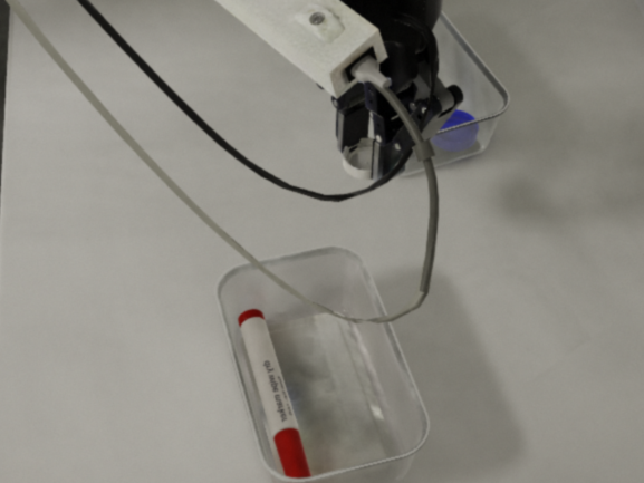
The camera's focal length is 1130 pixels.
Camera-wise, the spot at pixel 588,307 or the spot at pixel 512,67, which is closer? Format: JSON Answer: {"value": "spot at pixel 588,307"}
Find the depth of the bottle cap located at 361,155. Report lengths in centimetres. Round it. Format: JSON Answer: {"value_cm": 77}
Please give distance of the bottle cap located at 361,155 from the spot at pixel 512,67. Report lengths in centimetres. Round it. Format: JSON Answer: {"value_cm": 27}
